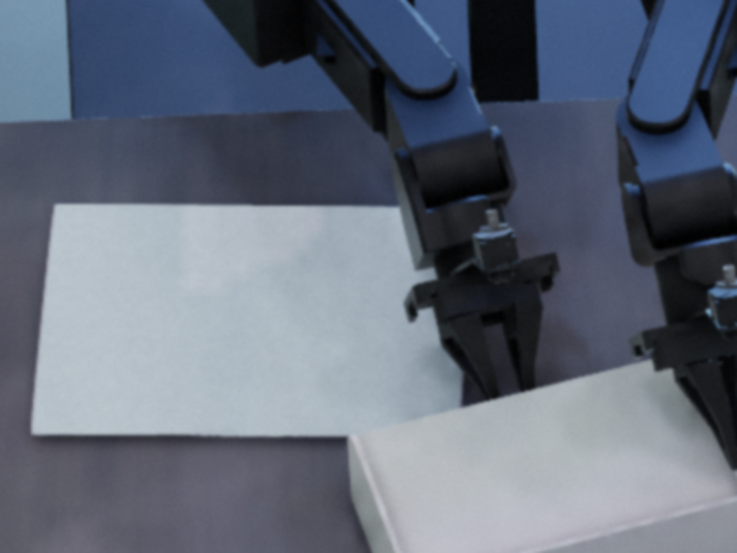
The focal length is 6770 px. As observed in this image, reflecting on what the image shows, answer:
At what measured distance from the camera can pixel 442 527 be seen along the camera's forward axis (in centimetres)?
449.5

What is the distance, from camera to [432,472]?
4526mm

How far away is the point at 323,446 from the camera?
182.47 inches

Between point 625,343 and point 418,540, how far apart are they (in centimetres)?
27.4

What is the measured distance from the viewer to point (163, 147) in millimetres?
4819

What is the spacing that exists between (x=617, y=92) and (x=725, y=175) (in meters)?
1.021

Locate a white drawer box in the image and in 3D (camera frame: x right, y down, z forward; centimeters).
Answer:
[459, 552], at (6.0, 18.2, 448.1)

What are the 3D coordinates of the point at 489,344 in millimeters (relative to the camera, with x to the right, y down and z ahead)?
(84, 47, 4687)

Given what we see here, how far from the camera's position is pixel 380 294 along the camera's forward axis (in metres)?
4.717

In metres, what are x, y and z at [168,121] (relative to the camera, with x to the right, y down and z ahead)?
(-0.143, -0.110, 4.835)

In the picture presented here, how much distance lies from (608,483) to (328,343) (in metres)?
0.274

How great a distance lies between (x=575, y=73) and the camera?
552.4cm

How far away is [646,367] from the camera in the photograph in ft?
15.016

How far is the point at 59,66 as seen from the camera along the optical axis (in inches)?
231.68
